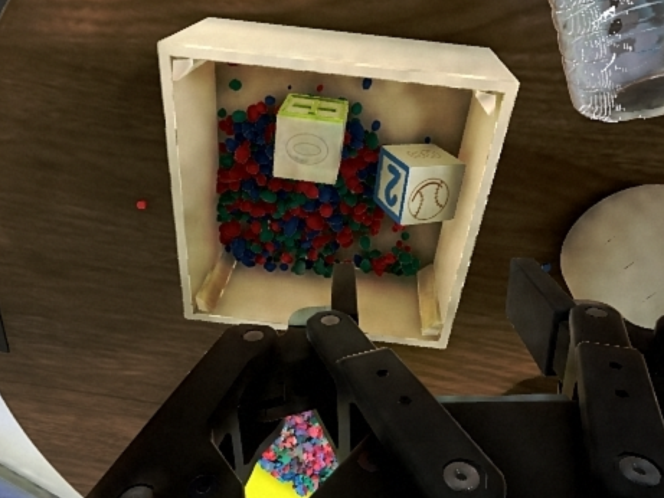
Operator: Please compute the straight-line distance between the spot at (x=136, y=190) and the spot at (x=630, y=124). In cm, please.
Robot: 26.4 cm
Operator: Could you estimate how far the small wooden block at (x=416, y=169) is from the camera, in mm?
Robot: 219 mm
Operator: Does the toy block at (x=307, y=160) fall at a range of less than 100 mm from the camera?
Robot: No
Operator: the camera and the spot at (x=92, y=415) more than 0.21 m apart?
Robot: Yes
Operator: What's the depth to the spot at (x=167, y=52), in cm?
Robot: 18.5 cm
